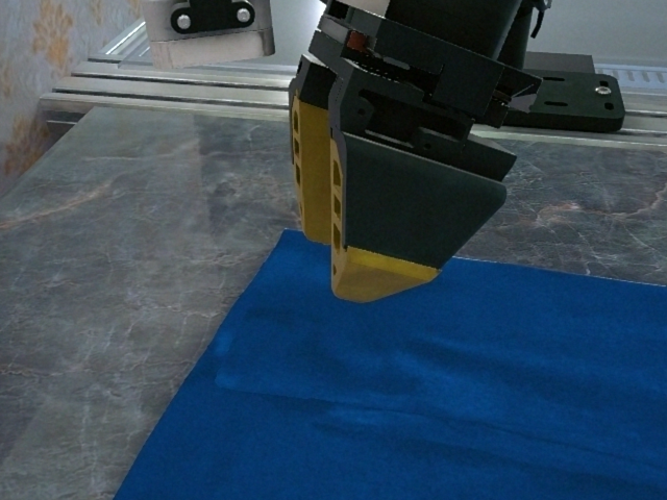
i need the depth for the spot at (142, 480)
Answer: about 10.0 in
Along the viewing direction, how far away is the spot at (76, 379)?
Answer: about 11.9 in
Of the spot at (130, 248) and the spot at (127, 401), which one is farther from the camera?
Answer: the spot at (130, 248)
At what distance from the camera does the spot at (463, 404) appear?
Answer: about 11.0 in
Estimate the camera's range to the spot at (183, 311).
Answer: about 13.2 in
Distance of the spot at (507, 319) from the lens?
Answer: about 12.5 in
